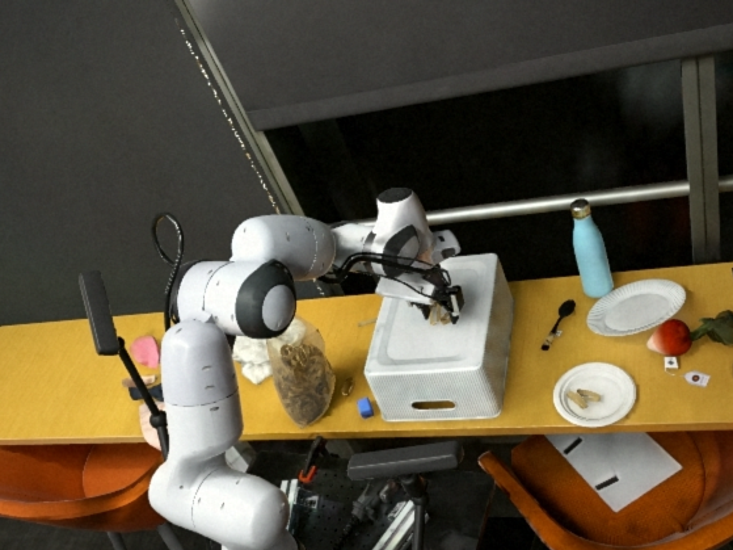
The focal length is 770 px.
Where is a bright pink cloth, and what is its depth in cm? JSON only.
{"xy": [142, 345], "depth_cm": 221.4}
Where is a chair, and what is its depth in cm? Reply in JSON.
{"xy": [632, 542], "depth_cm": 169.4}
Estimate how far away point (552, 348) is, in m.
1.771
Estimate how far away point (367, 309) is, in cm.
205.8
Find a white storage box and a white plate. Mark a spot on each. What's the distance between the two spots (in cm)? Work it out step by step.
White storage box: pixel (470, 352), depth ≈ 161.9 cm
White plate: pixel (586, 377), depth ≈ 168.3 cm
Offset across the image ≈ 26.7 cm
Depth offset = 168.3 - 161.9 = 6.4 cm
Total distance = sqrt(offset across the image^2 + depth offset^2) = sqrt(26.7^2 + 6.4^2) = 27.5 cm
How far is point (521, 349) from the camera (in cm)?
179.7
